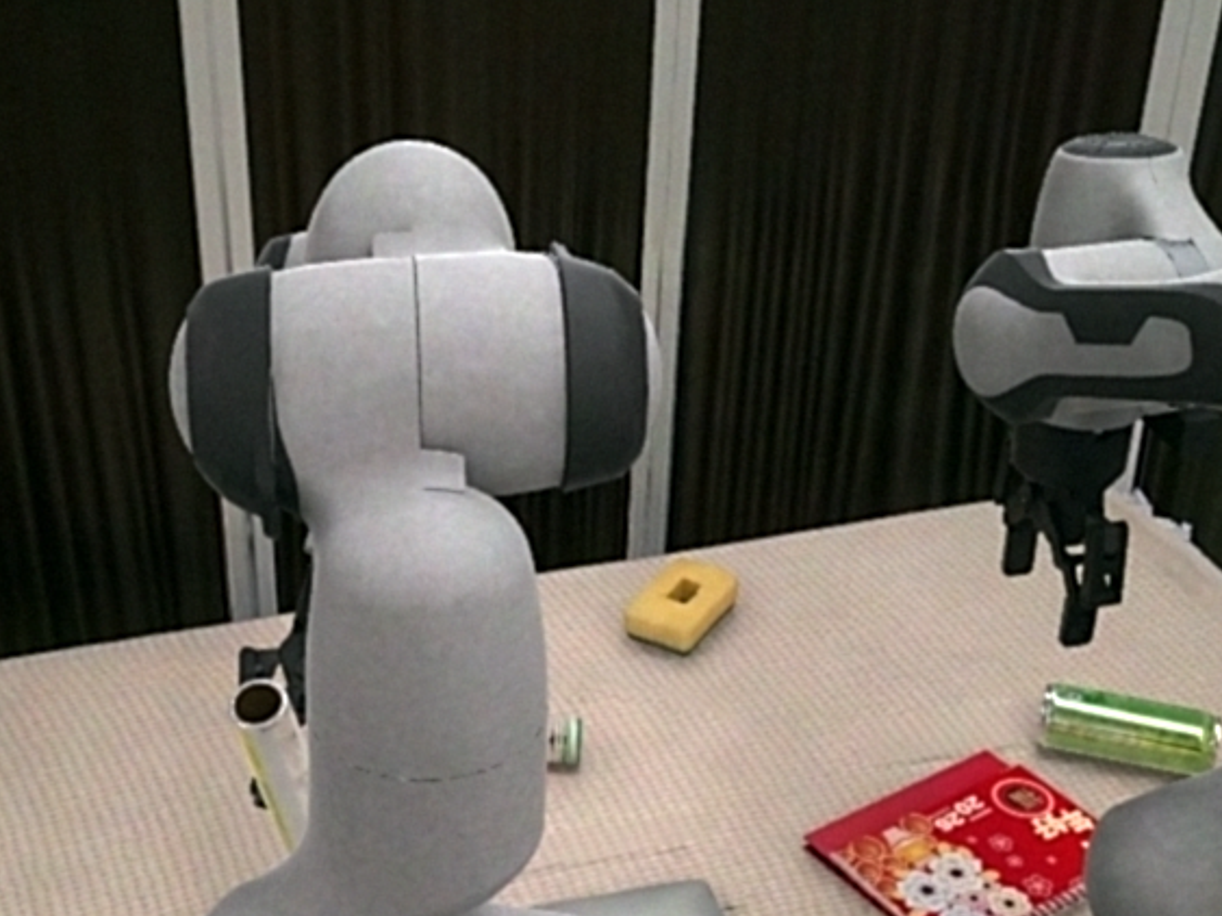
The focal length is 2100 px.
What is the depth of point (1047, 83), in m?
2.05
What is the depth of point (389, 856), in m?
0.94
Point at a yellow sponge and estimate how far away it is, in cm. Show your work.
Pixel: (663, 617)
Endpoints: (653, 580), (709, 631)
Span in pixels = √((709 − 653)² + (631 − 580)²) = 76 px
Real span ≈ 7.4 cm
Distance = focal length × real span / span in pixels = 2100 × 7.4 / 76 = 204.5 cm
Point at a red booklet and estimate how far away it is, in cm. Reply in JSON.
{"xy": [906, 856], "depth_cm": 166.8}
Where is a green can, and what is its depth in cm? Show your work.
Pixel: (1073, 730)
Endpoints: (1042, 711), (1217, 746)
Span in pixels = √((1217 − 1042)² + (746 − 711)²) = 178 px
Real span ≈ 14.4 cm
Distance = focal length × real span / span in pixels = 2100 × 14.4 / 178 = 169.9 cm
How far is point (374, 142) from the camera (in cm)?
206.0
